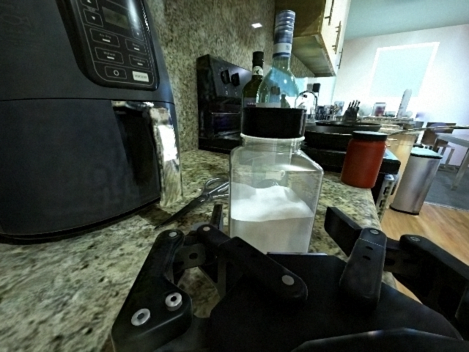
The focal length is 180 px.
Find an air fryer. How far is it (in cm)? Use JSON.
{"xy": [105, 147], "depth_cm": 22.2}
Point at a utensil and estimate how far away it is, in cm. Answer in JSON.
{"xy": [207, 195], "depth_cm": 35.4}
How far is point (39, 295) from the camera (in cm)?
17.0
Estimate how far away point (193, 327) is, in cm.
6.5
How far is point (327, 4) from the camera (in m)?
1.075
